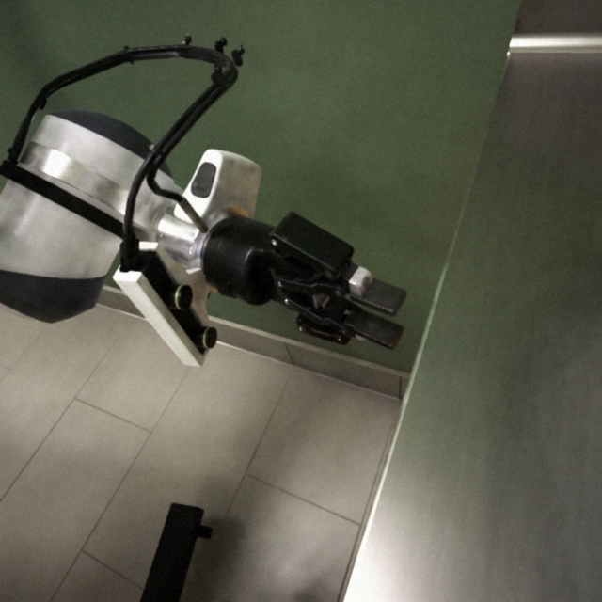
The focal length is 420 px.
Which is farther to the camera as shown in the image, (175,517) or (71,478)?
(71,478)

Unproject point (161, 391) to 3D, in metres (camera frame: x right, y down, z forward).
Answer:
(-0.410, 0.267, 1.220)

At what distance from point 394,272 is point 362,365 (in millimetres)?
375

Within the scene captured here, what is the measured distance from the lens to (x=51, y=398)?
1278mm

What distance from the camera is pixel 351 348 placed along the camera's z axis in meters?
0.977

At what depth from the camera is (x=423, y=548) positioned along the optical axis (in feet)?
0.517

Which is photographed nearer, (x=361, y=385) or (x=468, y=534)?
(x=468, y=534)

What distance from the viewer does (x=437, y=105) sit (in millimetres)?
434

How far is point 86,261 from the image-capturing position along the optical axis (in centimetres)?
33.6

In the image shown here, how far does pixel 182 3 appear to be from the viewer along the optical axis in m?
0.455

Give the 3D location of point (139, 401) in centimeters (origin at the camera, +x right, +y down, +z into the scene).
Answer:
(-47.2, 29.3, 121.5)

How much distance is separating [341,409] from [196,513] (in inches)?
16.63

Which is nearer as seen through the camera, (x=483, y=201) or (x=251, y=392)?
(x=483, y=201)

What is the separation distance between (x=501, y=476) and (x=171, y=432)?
1.106 m

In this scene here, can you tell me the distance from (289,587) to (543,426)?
0.914 m

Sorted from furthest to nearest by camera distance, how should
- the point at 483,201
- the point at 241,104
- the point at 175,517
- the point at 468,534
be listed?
the point at 175,517 > the point at 241,104 > the point at 483,201 > the point at 468,534

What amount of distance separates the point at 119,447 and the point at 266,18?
1098 mm

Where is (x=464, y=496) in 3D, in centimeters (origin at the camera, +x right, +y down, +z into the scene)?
(6.5, 7.8, 16.5)

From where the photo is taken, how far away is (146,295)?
0.991 feet

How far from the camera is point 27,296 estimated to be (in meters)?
0.312

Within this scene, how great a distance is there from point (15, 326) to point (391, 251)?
1.440 metres

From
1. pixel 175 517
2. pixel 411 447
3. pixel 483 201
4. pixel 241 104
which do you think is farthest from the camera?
pixel 175 517

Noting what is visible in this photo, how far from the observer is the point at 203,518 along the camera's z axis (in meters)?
0.997
